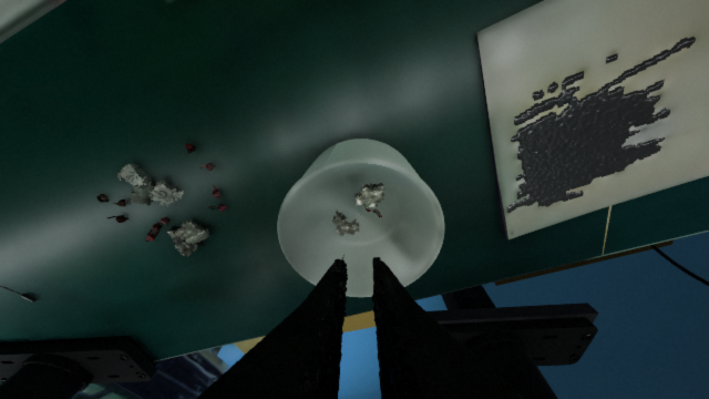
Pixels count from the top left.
what's the forward distance to the crumpled scraps seen at column 373, row 191 from the fingertips along the approach axis
Approx. 43 mm.
Please report the distance between the fingertips and the spot at pixel column 178, row 299.
The fingertips are 244 mm from the spot at pixel column 178, row 299.
What's the end-effector-frame vertical offset between the gripper's line and the crumpled scraps seen at column 373, row 191?
Go 20 mm up.
Say the move that gets the fingers lined up with the spot at pixel column 483, row 358.
Translate 123 mm to the right and 160 mm down.
How far must the end effector move forward until its tips are level with the spot at pixel column 677, row 4?
82 mm forward.
Going 100 mm along the direction the fingers point: short of the spot at pixel column 483, row 358 still? (Y/N)
N
How much should the hand move in the plane at right angles to the fingers to point right at the spot at pixel column 677, row 4?
That's 172 mm to the right and 114 mm up.
